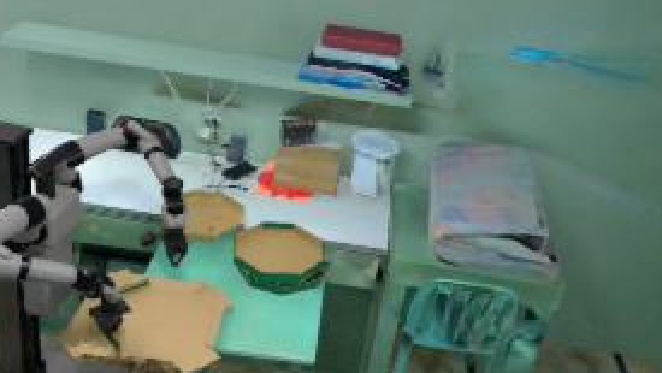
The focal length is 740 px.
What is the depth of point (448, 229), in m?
2.65
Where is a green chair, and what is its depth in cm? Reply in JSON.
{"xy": [470, 314], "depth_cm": 271.6}
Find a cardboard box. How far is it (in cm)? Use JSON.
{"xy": [321, 164], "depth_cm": 305.5}
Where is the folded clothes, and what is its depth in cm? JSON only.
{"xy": [379, 51], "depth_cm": 286.4}
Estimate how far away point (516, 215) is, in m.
2.66
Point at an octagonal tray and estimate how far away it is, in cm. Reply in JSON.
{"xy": [292, 256], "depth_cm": 263.4}
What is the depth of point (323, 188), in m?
3.10
